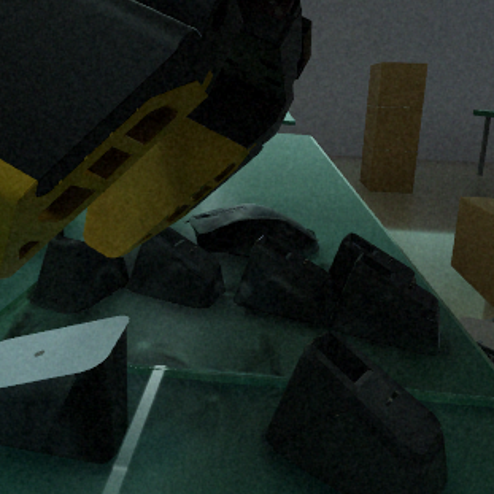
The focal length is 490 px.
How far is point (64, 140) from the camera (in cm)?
7.8
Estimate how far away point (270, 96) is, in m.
0.168
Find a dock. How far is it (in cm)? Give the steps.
Position in the image: (389, 453)
Edges: (332, 487), (397, 383)
Apparent size = sqrt((397 - 332)^2 + (487 - 383)^2) = 123 px
Actual size: about 4.6 cm
Distance from the camera = focal length * actual size / apparent size = 490 * 4.6 / 123 = 18.3 cm
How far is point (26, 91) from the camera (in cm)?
8.0
